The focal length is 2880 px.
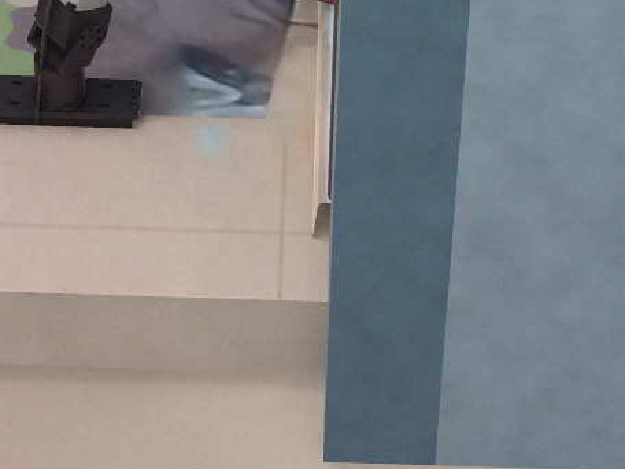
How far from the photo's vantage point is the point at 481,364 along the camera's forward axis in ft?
10.472

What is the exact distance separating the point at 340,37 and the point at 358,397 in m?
0.506

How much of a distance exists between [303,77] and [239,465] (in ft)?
1.911

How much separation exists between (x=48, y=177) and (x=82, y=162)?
0.162 ft

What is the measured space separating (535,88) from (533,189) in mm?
136

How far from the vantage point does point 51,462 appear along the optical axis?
328.6 centimetres

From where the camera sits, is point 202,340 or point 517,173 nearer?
point 517,173

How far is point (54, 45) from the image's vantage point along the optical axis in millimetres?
3514

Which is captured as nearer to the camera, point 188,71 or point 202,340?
point 202,340

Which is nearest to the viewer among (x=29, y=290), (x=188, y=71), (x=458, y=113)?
(x=458, y=113)

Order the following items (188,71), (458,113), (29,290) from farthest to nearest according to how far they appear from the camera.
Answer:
1. (188,71)
2. (29,290)
3. (458,113)

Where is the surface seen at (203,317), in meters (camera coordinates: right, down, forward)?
(-0.127, 0.096, 3.350)

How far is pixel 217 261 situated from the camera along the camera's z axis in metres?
3.372

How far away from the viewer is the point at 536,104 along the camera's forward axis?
2.949 metres

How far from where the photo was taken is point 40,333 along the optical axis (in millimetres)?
3372

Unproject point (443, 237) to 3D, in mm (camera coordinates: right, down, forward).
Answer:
(139, 4, 3070)

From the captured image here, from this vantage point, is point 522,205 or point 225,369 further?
point 225,369

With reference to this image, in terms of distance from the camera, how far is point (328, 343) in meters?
3.176

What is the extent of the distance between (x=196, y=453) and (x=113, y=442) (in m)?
0.098

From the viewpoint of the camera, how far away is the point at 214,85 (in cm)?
361.9

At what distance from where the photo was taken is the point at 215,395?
3375 mm

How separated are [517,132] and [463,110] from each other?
63mm

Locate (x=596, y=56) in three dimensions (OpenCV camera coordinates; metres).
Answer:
(0.287, -0.179, 2.907)
